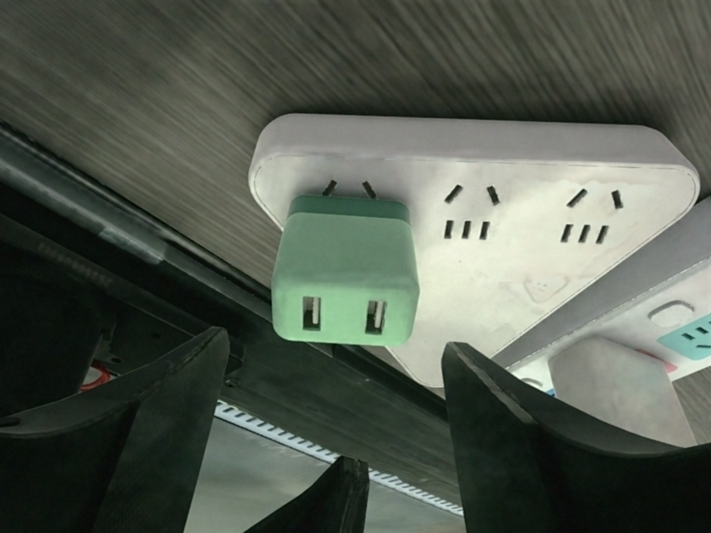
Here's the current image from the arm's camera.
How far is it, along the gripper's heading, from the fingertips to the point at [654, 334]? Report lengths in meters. 0.055m
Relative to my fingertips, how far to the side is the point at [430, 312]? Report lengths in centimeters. Right 3.4cm
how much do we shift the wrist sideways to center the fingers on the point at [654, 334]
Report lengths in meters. Right 0.141m
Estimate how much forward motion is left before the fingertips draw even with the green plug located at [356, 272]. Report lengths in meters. 0.007m
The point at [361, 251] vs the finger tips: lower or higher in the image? Higher
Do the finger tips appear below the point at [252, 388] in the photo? Nope
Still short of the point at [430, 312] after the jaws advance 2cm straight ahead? Yep
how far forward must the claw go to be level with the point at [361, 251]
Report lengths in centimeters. 1.7cm
